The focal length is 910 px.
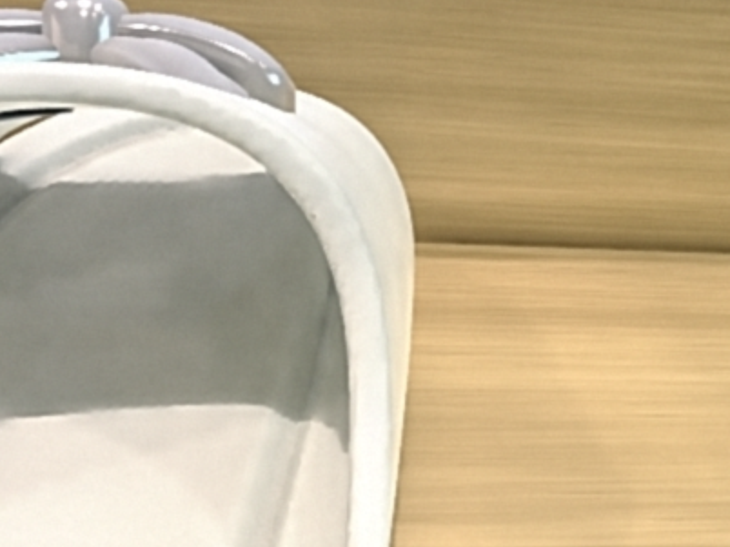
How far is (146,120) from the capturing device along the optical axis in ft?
0.66

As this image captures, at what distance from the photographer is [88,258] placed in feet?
0.57

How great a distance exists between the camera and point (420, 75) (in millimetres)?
224

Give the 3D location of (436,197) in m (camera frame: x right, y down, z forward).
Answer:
(0.019, -0.020, 0.241)

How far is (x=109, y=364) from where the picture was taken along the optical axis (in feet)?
0.50

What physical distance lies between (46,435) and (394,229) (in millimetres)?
59

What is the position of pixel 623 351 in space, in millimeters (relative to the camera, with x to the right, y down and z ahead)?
(60, 18, 208)

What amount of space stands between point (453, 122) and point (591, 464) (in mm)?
97

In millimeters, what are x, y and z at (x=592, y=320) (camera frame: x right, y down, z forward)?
(56, 12, 218)

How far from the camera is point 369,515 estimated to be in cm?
10.1

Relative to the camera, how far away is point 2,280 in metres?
0.17

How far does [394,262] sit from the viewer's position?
0.426 feet

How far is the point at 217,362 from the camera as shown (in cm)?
15.4

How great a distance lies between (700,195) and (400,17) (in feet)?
0.32

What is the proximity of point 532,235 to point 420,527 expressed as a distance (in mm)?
112

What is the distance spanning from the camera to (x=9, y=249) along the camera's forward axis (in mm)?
173
